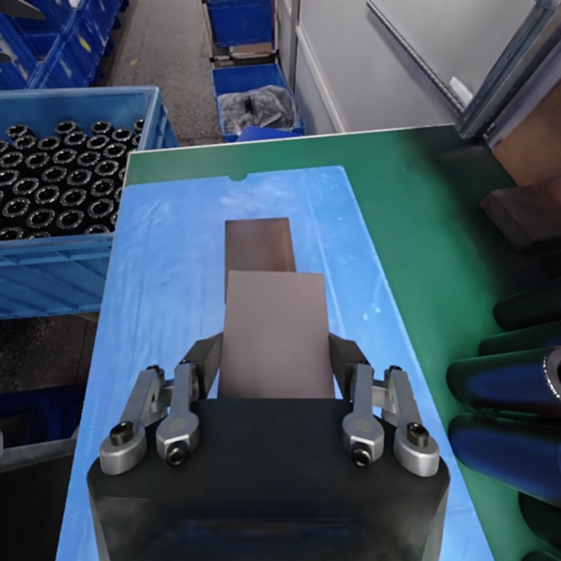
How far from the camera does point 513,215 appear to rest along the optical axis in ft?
1.041

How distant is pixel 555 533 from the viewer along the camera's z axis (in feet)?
0.595

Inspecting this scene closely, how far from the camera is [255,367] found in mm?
148

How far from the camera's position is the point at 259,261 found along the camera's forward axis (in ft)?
0.817

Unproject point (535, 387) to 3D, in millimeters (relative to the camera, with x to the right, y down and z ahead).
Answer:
(183, 77, 165)

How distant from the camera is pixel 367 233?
332 mm

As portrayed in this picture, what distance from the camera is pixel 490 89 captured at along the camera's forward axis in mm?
368

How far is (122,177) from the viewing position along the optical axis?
467mm

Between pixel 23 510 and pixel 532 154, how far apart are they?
0.831 meters

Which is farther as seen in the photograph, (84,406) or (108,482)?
(84,406)

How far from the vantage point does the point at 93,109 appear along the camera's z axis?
53.7 centimetres

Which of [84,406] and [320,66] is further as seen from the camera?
[320,66]

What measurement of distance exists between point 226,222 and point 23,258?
374 mm

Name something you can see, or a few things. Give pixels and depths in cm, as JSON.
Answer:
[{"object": "black cylinder", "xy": [537, 371], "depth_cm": 16.4}, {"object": "sanding sponge", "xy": [525, 204], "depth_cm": 32.5}]

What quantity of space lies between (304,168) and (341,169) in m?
0.062

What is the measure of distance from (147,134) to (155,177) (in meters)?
0.138

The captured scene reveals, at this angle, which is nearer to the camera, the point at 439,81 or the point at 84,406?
the point at 84,406

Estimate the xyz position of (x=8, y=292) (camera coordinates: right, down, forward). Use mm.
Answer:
(-562, 25, 475)
